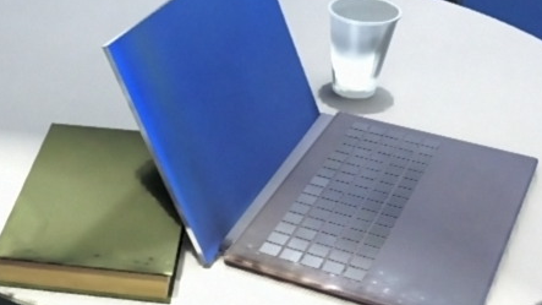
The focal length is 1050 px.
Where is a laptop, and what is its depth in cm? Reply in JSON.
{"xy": [433, 223], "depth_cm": 93.0}
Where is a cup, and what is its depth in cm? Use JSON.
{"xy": [370, 34], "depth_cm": 112.3}
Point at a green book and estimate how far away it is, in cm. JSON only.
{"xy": [100, 240], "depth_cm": 86.4}
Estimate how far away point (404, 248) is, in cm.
89.6
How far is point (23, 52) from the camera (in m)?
1.27
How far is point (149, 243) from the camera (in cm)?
86.2
